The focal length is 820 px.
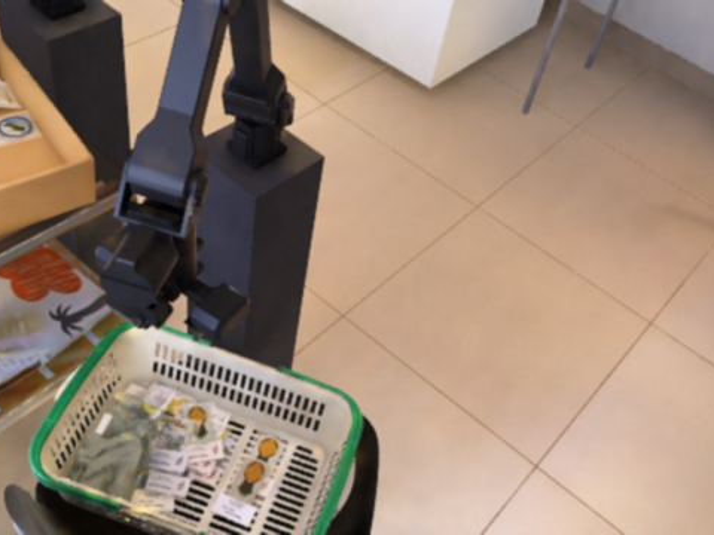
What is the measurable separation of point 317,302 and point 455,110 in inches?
38.63

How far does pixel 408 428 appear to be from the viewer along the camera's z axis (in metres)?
1.867

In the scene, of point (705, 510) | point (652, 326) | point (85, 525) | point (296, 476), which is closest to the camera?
point (85, 525)

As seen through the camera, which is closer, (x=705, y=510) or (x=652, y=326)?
(x=705, y=510)

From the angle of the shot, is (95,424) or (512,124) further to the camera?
(512,124)

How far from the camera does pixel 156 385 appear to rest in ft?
4.369

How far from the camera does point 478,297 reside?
2.168 metres

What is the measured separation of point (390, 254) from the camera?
2.226 m

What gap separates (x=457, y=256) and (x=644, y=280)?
549 millimetres

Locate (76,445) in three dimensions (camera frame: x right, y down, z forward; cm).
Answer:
(-41.2, 26.1, 121.9)

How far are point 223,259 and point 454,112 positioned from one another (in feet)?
5.288

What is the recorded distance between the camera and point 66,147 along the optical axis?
3.560 ft

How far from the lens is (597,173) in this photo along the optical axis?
8.546ft

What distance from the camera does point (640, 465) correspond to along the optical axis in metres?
1.890

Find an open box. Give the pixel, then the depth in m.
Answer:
[24, 190], 0.981 m

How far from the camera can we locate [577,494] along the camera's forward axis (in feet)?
5.960

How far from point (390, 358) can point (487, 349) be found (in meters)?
0.255

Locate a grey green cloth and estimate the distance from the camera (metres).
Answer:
[119,451], 1.200 metres

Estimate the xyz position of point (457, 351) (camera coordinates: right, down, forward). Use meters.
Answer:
(0.251, 0.210, 2.037)
